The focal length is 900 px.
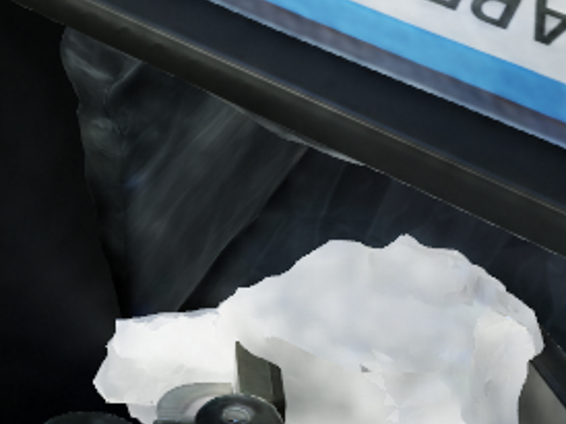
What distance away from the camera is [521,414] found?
0.154m

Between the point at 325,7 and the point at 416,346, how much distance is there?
141mm

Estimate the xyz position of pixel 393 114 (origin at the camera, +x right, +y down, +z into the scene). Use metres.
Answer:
(0.028, -0.025, 0.236)

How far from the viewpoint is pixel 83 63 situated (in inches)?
13.07

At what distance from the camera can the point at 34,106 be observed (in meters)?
0.384

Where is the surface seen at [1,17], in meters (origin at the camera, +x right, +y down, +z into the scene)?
(-0.109, -0.075, 0.334)

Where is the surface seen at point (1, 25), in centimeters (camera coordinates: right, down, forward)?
(-11.0, -7.2, 33.6)

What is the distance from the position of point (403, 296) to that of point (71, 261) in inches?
14.72

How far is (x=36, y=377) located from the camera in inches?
20.37

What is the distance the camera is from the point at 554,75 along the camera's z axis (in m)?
0.239

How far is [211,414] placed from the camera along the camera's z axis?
0.123 m

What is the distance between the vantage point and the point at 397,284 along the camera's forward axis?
14.7 centimetres

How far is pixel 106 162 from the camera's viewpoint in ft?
1.307

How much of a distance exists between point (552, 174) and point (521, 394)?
87mm

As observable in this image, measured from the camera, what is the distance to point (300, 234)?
65.4 centimetres
